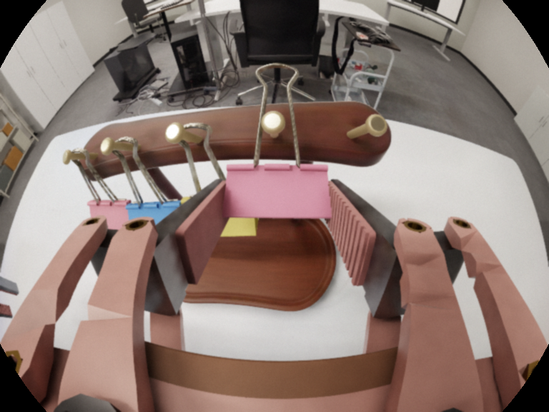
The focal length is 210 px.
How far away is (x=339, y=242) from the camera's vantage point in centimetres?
7.8

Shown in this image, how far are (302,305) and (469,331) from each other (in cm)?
28.9

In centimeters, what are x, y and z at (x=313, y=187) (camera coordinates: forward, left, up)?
(9.9, -1.8, 0.9)

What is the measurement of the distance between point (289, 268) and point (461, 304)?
285 mm

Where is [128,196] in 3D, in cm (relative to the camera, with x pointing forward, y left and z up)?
(31.0, 25.6, 1.7)

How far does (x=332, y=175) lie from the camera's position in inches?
12.43

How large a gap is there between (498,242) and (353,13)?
1.472 meters

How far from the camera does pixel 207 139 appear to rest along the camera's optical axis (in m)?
0.101

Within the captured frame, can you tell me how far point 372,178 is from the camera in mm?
313

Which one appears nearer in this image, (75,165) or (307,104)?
(307,104)

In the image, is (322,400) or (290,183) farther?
(290,183)

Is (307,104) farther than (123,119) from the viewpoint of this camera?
No

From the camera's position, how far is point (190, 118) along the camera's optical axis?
12.7 centimetres

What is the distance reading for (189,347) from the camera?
0.687 feet

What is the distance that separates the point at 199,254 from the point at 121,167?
0.359 feet

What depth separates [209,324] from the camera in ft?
0.736

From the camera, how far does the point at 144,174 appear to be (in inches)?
4.55

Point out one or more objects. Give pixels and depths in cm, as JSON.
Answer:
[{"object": "pink binder clip", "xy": [277, 201], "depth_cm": 9.6}, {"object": "blue binder clip", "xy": [156, 210], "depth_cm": 13.6}]
